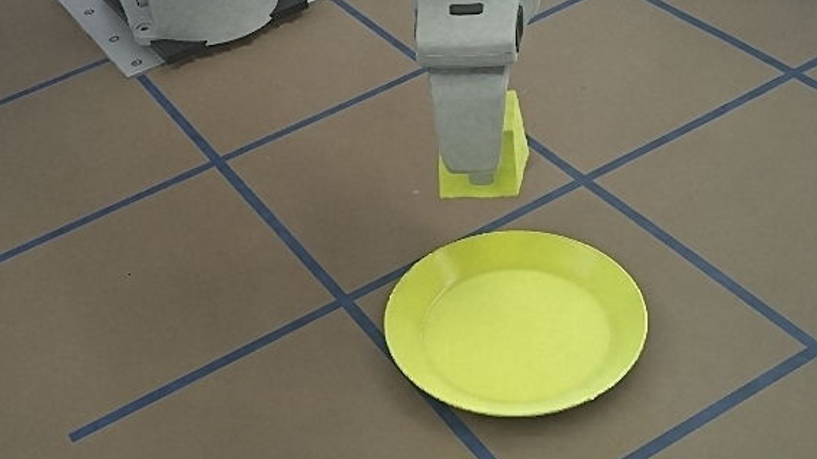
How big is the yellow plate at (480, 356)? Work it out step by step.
Real span ≈ 18.6 cm
Edge pixels: (384, 324), (647, 324)
Apparent span = 647 - 384 = 263 px
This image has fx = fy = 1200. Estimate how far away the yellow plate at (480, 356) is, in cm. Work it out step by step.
Distance = focal length × real span / apparent span = 1200 × 18.6 / 263 = 84.9 cm
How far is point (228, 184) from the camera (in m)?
1.081
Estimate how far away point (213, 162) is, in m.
1.112
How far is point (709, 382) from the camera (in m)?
0.815
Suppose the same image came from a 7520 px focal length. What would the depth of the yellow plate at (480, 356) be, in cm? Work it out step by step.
Distance = focal length × real span / apparent span = 7520 × 18.6 / 263 = 531.8 cm
